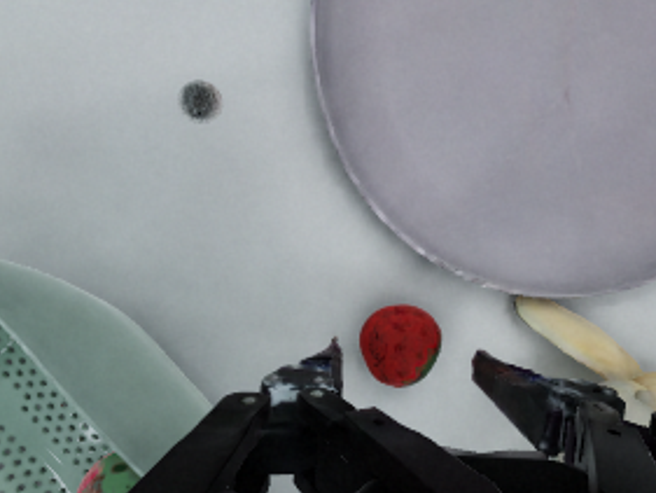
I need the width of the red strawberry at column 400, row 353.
Approximately 4.2 centimetres.

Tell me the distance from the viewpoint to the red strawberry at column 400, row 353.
About 17.9 centimetres.

